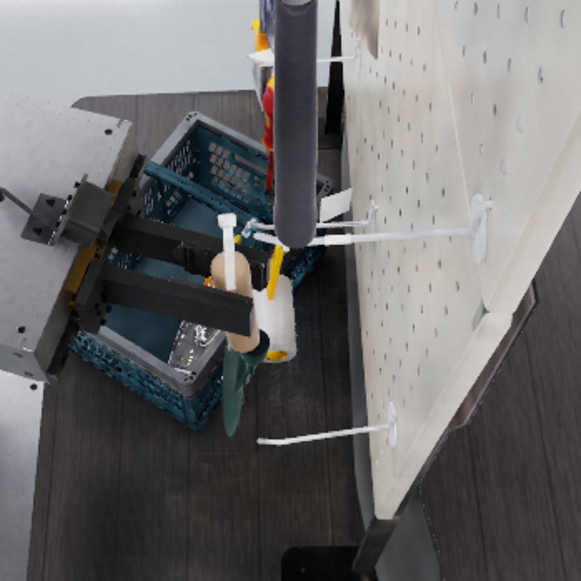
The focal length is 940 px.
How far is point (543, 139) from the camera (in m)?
0.339
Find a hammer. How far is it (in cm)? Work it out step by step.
Pixel: (300, 80)
Endpoints: (273, 114), (317, 114)
Size in pixels = 317 - 273 = 44 px
Real size: about 1.7 cm
Depth = focal length * real size / size in pixels = 940 * 1.7 / 44 = 36.3 cm
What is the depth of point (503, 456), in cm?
105.9
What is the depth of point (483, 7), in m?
0.416
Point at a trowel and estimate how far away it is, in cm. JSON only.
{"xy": [237, 360], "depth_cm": 58.7}
